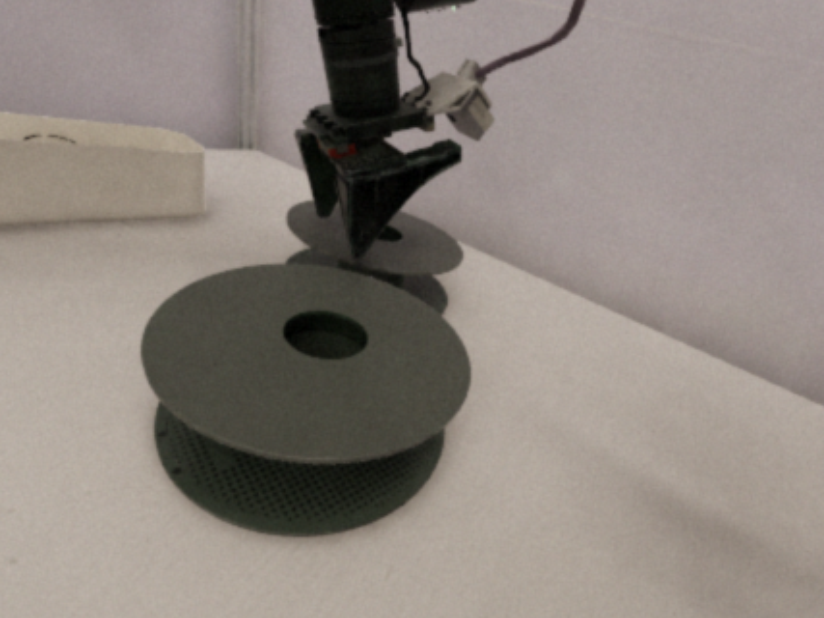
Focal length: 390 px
would the dark grey spool at pixel 317,385 be more than 0.3 m across
[1] No
[2] Yes
Answer: 1
Need depth of the dark grey spool at pixel 317,385 from the camera.
[1] 0.82 m
[2] 0.42 m
[3] 0.22 m
Answer: 3
